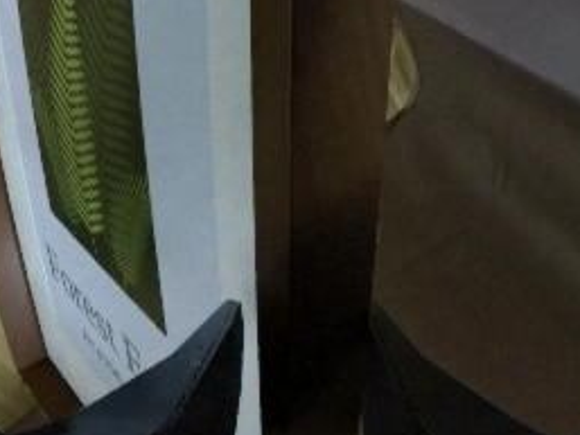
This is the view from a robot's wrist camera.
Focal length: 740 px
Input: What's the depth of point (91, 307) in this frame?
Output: Approximately 26.3 cm
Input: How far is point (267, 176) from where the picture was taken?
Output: Approximately 10.1 cm
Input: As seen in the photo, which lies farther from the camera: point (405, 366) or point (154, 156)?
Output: Point (154, 156)
